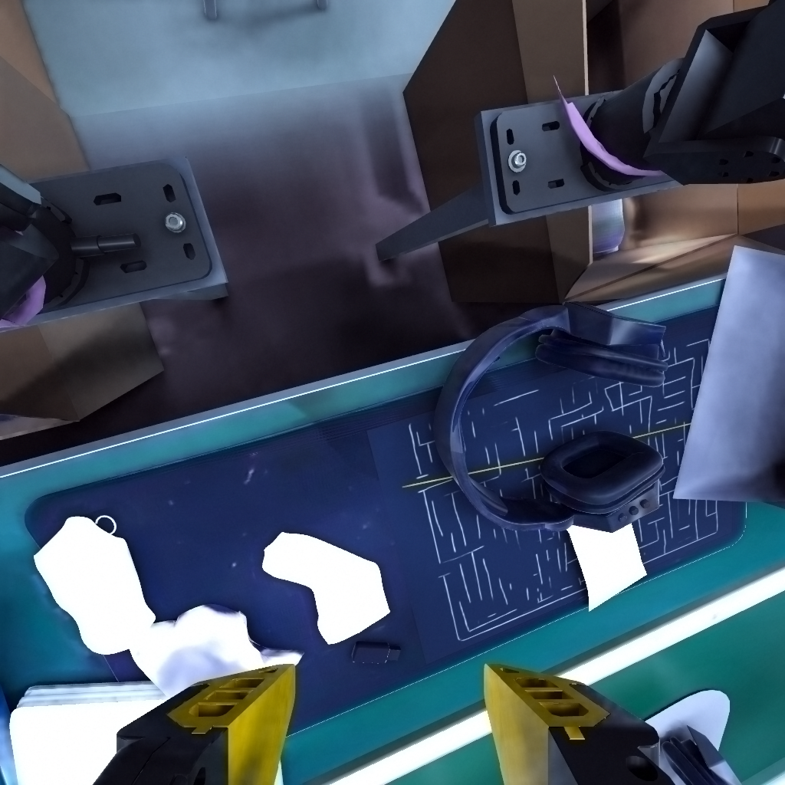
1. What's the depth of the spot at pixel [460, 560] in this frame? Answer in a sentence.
The range from the camera to the spot at pixel [460, 560] is 398 mm.
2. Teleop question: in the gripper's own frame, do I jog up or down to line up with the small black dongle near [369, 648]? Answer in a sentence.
To aim directly at the small black dongle near [369, 648], the end effector must shift, in its own frame, down.
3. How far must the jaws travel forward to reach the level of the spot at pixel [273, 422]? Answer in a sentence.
The fingertips would come level with the spot at pixel [273, 422] after a forward move of 171 mm.
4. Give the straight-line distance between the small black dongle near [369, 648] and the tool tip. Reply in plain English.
Distance from the fingertips to the small black dongle near [369, 648]: 264 mm.
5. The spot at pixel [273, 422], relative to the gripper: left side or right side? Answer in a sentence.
With the gripper as reference, the spot at pixel [273, 422] sits to the left.
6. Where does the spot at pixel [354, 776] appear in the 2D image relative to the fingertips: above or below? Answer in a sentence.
In the 2D image, the spot at pixel [354, 776] is below the fingertips.
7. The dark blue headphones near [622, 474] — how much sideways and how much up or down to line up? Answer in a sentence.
To line the gripper up with the dark blue headphones near [622, 474], it should move 186 mm right and 44 mm up.
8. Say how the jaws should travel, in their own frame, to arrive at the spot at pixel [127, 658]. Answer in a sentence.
Measured from the fingertips in the gripper's frame, the spot at pixel [127, 658] lies 216 mm left, 110 mm down and 179 mm forward.
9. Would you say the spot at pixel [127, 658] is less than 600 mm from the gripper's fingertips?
Yes
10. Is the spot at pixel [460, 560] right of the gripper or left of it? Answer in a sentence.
From the hand's current position, the spot at pixel [460, 560] is to the right.
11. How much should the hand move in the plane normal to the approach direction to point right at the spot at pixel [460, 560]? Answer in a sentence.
In the end effector's frame, pointing the fingers straight at the spot at pixel [460, 560] calls for a shift of 68 mm right and 55 mm down.
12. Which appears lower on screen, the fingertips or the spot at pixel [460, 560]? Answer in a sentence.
In the photo, the fingertips appear lower than the spot at pixel [460, 560].
